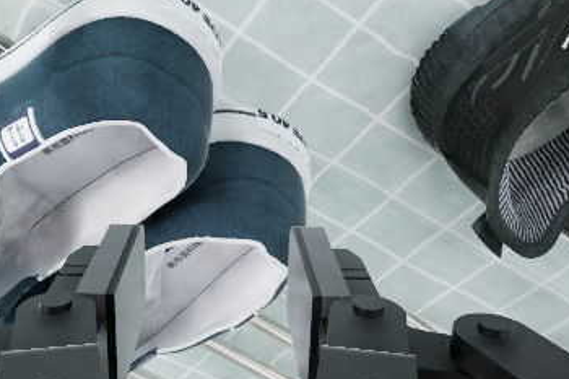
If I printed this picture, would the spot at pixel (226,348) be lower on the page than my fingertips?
yep
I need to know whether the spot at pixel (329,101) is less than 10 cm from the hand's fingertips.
nope
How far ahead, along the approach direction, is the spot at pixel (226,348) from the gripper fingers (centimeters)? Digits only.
25
